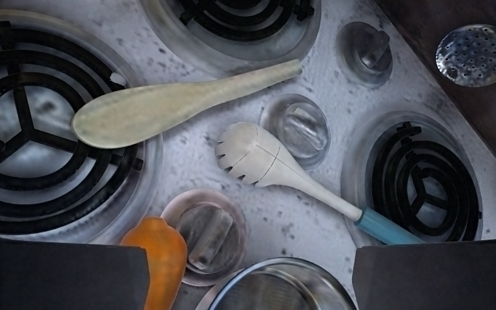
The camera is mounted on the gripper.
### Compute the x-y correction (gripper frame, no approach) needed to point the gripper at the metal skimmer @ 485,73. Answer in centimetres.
right by 17.6, then down by 3.6

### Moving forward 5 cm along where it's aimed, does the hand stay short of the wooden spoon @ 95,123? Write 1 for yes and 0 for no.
1

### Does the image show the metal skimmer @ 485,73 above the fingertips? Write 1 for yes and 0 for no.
1

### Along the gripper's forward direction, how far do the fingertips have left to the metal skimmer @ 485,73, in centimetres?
23.8

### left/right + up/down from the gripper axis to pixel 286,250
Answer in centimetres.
right by 2.3, then down by 11.1

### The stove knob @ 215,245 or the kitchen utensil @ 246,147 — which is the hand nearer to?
stove knob

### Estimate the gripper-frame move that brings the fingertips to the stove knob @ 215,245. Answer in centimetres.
left by 1.8, then down by 7.9, then forward by 9.7

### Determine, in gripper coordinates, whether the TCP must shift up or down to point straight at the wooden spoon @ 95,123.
down

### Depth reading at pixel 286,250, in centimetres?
28.5

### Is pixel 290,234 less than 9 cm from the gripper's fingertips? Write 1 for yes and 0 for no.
0

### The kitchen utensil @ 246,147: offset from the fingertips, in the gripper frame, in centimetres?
left by 0.2, then down by 4.4, then forward by 14.0

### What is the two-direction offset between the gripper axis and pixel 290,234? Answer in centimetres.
right by 2.6, then down by 10.5

